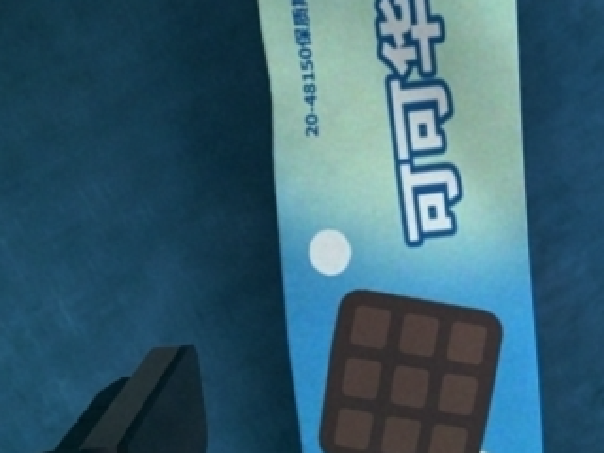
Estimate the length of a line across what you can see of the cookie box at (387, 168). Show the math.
Actual span ≈ 5.3 cm
Edges: (273, 175), (524, 160)
Span in pixels = √((524 − 273)² + (175 − 160)²) = 251 px
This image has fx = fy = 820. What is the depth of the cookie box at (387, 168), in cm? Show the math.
Depth = focal length × actual span ÷ span in pixels = 820 × 5.3 ÷ 251 = 17.3 cm
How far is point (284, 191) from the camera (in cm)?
17.3
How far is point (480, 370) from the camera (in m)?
0.181
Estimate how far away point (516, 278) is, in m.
0.178
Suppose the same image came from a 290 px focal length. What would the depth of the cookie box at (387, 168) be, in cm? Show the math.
Depth = focal length × actual span ÷ span in pixels = 290 × 5.3 ÷ 251 = 6.1 cm
